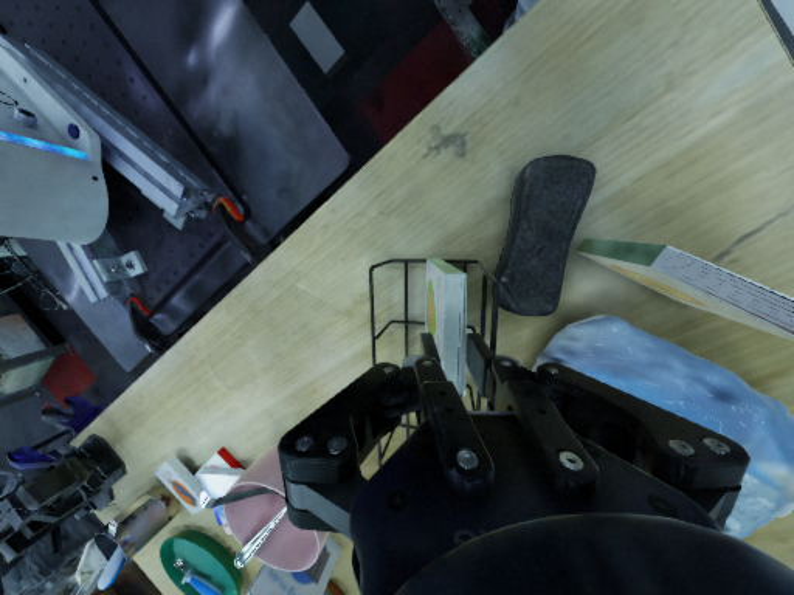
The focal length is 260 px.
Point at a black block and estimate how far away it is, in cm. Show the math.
Pixel: (534, 236)
Edge pixels: (515, 314), (562, 155)
Apparent size = √((562 - 515)² + (314 - 155)²) = 166 px
True size ≈ 12.6 cm
Depth = focal length · true size / apparent size = 260 · 12.6 / 166 = 19.7 cm
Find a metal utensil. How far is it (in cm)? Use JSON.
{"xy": [238, 561], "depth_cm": 30.8}
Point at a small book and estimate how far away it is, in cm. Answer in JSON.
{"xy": [697, 278], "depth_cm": 13.4}
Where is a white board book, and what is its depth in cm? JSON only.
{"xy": [189, 490], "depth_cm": 42.9}
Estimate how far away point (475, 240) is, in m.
0.251
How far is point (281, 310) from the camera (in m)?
0.327
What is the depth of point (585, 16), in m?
0.194
